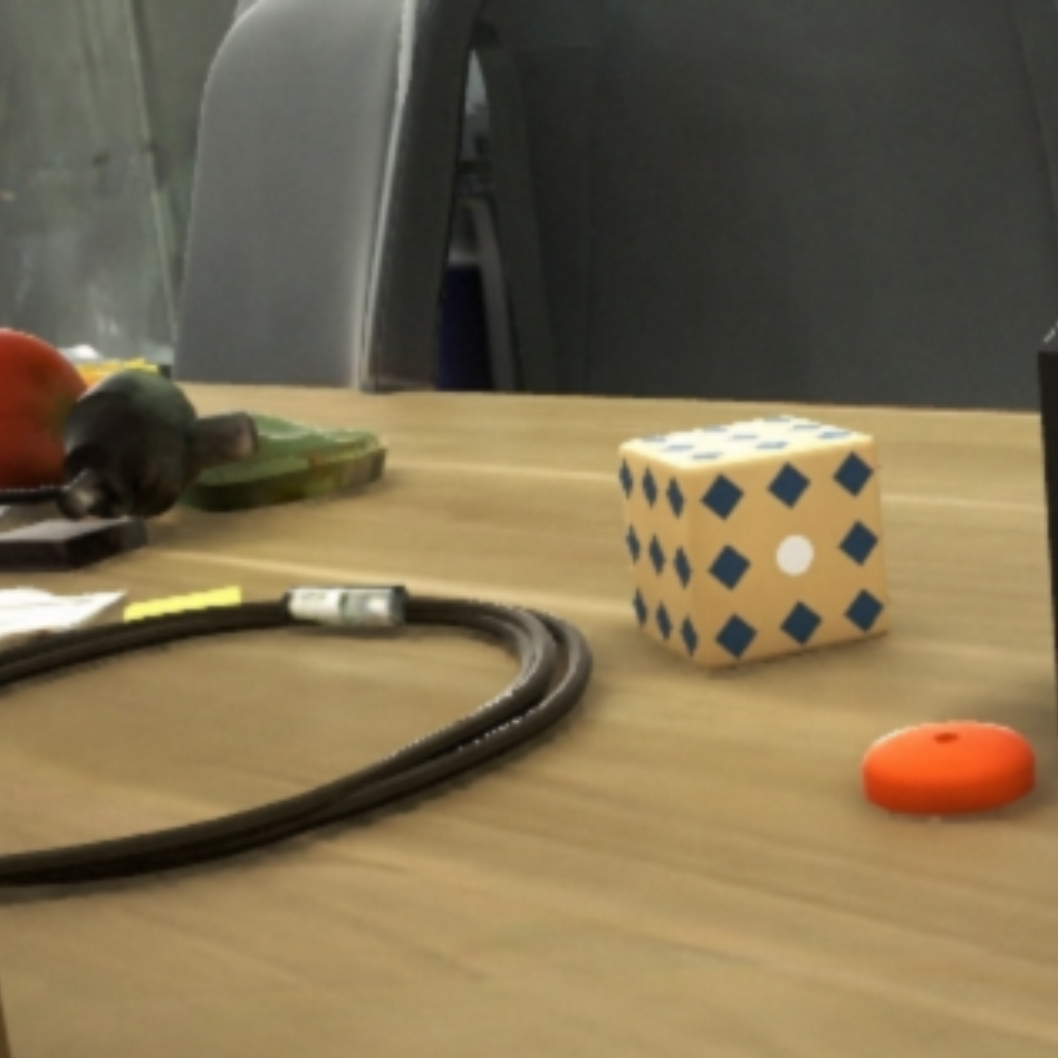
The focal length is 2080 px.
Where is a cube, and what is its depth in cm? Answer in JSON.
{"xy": [801, 507], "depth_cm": 54.8}
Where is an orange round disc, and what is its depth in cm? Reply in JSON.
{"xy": [975, 775], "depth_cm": 42.8}
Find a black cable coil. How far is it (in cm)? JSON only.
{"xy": [500, 621], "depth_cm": 59.9}
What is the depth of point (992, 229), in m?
1.405
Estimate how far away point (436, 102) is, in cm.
117.5
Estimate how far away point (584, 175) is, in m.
1.472
